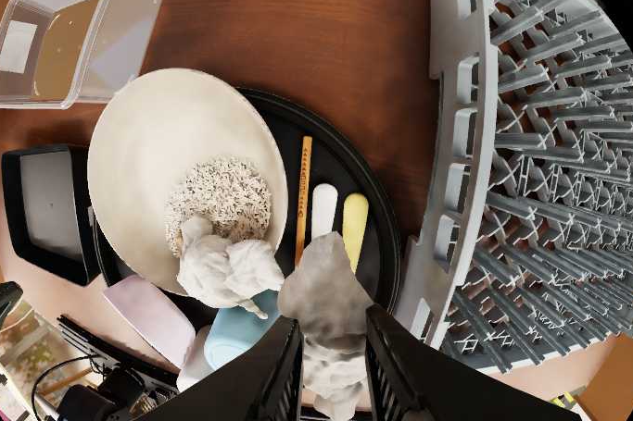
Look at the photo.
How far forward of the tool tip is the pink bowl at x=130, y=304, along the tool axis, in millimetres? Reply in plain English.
Counting only the direction the gripper points, the pink bowl at x=130, y=304 is ahead of the jaw tips by 72 mm.

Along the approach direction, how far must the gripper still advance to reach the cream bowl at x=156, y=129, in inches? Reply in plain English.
Along where the gripper points, the separation between its tips and the cream bowl at x=156, y=129 is 6.1 in.

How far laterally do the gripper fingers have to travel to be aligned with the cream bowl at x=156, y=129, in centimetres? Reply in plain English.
To line the gripper up with the cream bowl at x=156, y=129, it needs to move 16.6 cm left.

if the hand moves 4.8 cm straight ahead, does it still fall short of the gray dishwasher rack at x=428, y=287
yes

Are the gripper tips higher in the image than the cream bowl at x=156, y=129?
No.

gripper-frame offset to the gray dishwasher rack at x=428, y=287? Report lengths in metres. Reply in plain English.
Measured from the fingertips in the gripper's frame, the gray dishwasher rack at x=428, y=287 lies 0.079 m right, 0.054 m down and 0.085 m forward.

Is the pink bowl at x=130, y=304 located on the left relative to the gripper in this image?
yes

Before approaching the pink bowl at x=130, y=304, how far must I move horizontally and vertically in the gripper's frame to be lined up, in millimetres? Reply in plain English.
The alignment correction needed for the pink bowl at x=130, y=304 in gripper coordinates is 179 mm left and 80 mm down.

